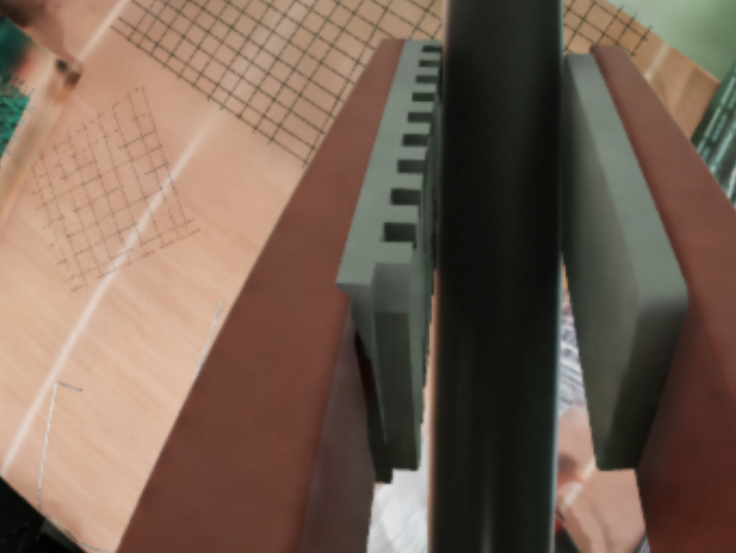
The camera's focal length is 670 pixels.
distance camera to point (661, 249) (millimeters) ... 39
point (454, 141) distance to camera (millimeters) ... 66
camera depth of point (454, 46) (millimeters) ... 67
